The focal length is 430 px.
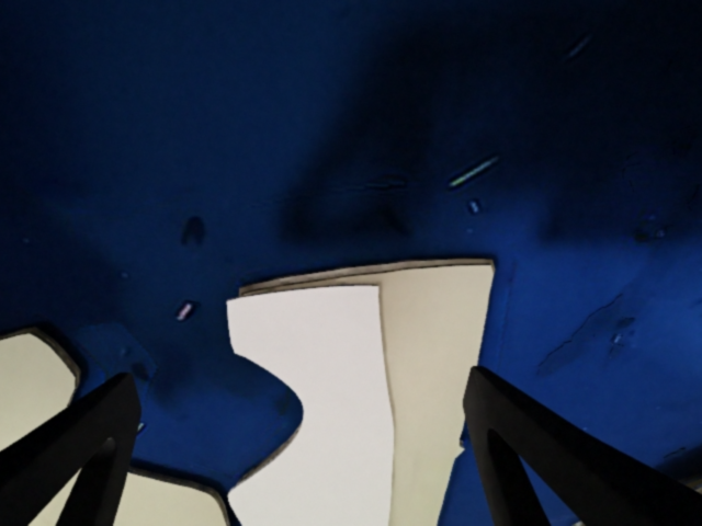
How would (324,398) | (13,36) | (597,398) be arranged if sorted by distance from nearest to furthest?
1. (13,36)
2. (324,398)
3. (597,398)

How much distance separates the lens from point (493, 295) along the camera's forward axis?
0.162 meters

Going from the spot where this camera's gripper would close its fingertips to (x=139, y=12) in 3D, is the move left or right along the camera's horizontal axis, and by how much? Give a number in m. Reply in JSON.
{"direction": "left", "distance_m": 0.045}

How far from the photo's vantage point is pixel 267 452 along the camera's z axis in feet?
0.623

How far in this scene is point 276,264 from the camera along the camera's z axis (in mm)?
149

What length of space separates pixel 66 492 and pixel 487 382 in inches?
7.70

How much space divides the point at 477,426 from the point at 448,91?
0.307ft

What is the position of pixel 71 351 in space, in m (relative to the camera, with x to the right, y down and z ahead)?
(-0.108, 0.034, 0.158)

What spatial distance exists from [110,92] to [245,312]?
0.262 ft

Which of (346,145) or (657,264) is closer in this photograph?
(346,145)

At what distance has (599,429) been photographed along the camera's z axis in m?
0.199

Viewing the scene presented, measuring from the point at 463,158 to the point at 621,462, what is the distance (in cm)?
9.5

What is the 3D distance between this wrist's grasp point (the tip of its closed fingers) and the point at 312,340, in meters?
0.048

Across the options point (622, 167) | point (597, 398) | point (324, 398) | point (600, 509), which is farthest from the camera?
point (597, 398)

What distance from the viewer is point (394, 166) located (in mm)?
137

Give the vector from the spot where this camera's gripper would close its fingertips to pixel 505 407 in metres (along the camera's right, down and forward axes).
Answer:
(0.044, -0.001, -0.016)

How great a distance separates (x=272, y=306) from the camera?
0.485ft

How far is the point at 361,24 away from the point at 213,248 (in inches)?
3.27

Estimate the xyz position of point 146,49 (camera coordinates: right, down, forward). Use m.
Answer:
(-0.057, -0.060, 0.116)

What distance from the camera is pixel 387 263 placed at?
0.150 m

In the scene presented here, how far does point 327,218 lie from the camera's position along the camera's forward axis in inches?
5.63

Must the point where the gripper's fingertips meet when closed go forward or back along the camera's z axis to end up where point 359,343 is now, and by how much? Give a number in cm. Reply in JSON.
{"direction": "forward", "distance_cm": 5.0}

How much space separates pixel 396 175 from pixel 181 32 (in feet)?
0.245

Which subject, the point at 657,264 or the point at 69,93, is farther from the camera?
the point at 657,264

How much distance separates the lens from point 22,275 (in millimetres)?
143

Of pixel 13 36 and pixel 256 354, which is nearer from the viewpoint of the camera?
pixel 13 36

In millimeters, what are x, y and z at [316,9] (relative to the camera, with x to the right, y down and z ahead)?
(-10, -69, 116)
